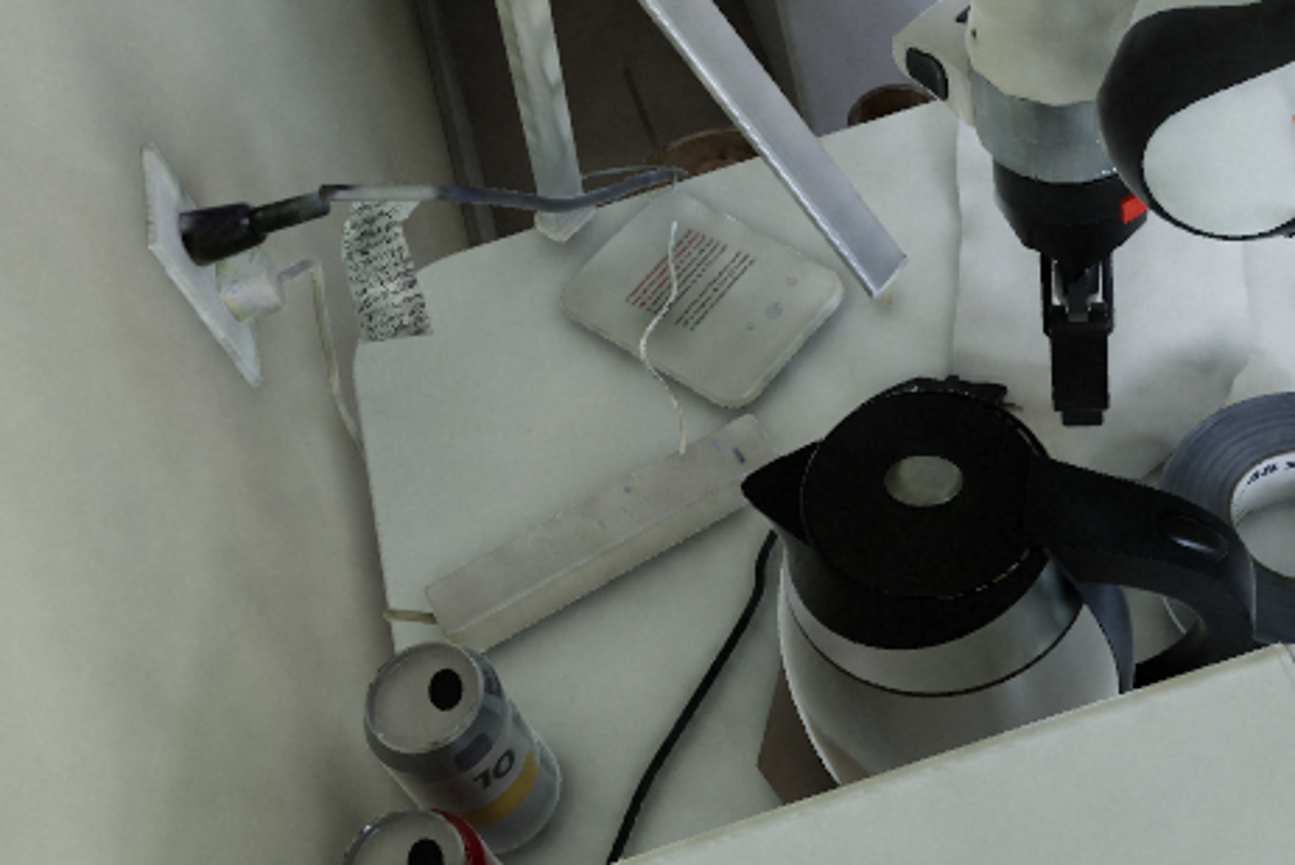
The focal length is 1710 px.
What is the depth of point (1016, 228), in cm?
80.0
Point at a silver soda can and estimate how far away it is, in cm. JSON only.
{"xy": [476, 768], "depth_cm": 79.1}
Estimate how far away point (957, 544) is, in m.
0.68
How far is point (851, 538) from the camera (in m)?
0.69
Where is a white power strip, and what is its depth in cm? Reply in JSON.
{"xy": [546, 558], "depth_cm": 93.0}
